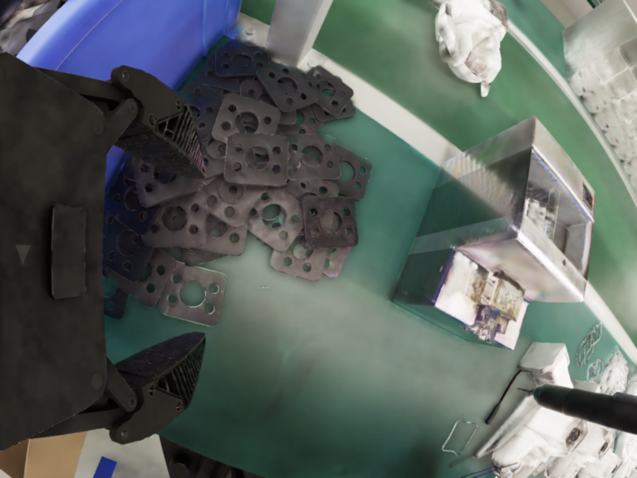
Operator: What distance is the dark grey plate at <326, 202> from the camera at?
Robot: 0.304 m
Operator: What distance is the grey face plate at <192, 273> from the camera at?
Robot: 0.270 m
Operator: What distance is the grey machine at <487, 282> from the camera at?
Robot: 0.267 m
